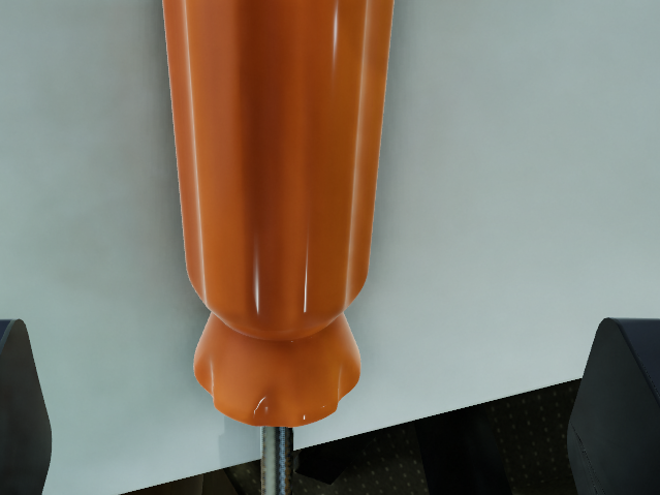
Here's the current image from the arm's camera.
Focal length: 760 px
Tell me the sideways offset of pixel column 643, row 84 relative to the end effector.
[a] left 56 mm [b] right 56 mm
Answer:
b
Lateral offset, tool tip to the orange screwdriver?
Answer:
left 5 mm
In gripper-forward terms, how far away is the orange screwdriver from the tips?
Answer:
20 mm
